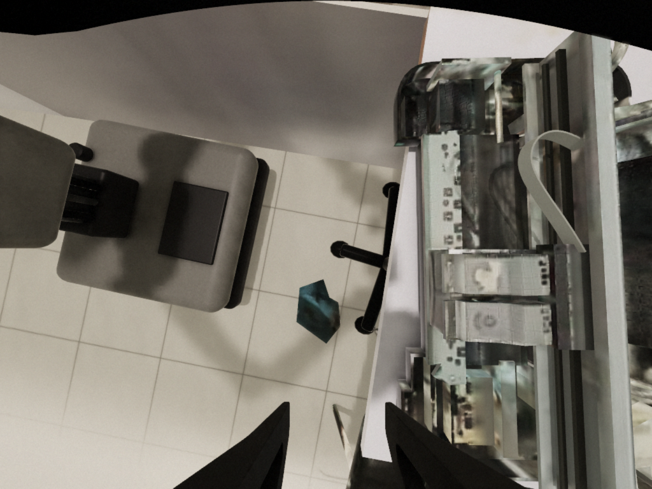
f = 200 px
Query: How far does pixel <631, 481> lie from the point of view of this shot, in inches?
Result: Maybe 5.5 inches.
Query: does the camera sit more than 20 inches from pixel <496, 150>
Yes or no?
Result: No.
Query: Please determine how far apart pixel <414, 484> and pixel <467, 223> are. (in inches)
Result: Straight line: 8.7 inches.
